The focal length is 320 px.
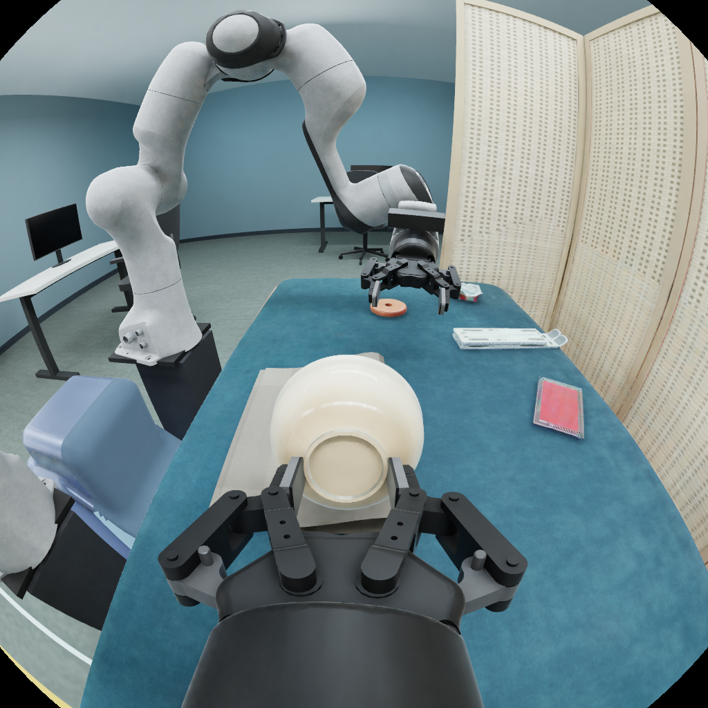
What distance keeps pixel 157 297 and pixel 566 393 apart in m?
0.768

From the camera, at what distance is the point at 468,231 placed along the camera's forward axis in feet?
3.006

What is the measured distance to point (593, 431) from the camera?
39.5 centimetres

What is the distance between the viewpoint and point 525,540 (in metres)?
0.268

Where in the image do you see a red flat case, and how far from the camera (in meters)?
[567,417], 0.412 meters

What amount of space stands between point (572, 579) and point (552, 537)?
0.059 metres

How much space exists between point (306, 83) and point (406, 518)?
564mm

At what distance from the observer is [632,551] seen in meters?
0.218

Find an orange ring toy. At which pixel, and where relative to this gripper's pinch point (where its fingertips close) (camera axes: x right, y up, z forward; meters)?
(388, 309), offset (0.085, 0.176, 0.552)

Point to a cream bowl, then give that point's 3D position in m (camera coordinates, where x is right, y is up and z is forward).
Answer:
[353,404], at (0.000, -0.030, 0.184)

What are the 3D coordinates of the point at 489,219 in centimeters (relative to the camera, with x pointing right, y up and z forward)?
(43.6, 43.1, 89.1)

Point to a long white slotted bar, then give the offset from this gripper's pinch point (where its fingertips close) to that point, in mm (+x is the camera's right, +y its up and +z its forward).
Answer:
(474, 342), offset (244, 94, 417)

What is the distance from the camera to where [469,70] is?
631mm

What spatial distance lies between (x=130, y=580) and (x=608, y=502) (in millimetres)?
571

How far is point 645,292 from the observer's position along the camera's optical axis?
0.567m

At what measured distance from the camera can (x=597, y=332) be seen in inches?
31.12

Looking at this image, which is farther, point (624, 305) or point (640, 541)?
point (624, 305)

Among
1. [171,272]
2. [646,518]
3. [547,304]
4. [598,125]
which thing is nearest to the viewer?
[646,518]

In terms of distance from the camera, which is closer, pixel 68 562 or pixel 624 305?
pixel 68 562

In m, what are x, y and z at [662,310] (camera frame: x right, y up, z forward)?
(0.746, 0.106, 0.504)

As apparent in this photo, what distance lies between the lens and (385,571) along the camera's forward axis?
0.082 metres
